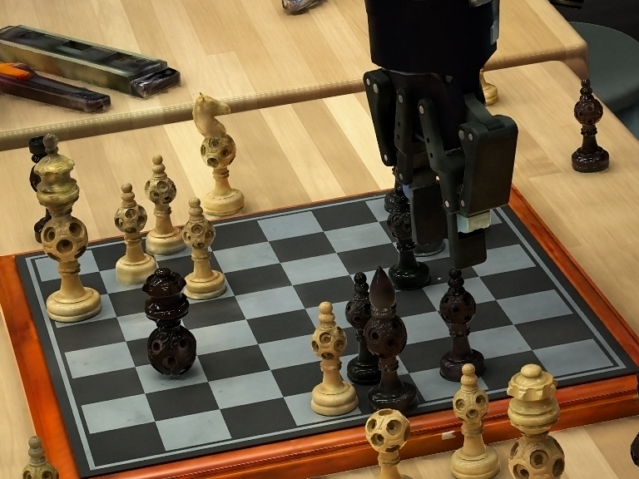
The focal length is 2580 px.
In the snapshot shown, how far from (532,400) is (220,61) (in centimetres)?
88.1

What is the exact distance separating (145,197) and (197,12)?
42.8cm

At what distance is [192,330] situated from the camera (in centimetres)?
165.9

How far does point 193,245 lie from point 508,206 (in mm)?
240

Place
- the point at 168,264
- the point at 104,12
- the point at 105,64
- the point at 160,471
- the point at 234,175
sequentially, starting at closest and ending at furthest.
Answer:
the point at 160,471 → the point at 168,264 → the point at 234,175 → the point at 105,64 → the point at 104,12

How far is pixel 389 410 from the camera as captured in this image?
57.16 inches

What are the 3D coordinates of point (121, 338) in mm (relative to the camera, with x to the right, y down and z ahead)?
(-128, 64, 1657)

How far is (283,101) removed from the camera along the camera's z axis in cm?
211.3

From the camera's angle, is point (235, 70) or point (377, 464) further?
point (235, 70)

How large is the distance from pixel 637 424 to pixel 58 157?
1.356ft

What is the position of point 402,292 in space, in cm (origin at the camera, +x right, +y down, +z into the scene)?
(5.4, 3.4, 168.2)

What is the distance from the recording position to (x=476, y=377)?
146.8 centimetres

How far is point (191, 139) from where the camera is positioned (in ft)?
6.66

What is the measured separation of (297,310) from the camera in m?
1.67

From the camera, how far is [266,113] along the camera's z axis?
6.786ft

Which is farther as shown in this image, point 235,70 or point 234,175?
point 235,70

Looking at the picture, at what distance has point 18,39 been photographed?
224.3cm
